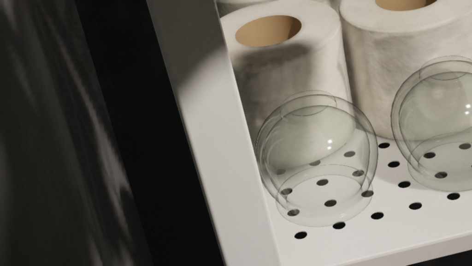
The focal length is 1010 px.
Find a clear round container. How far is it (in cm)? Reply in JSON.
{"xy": [309, 127], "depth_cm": 61.6}
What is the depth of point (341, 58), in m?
0.69
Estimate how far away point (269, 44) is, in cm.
73.7
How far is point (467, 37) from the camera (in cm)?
67.0
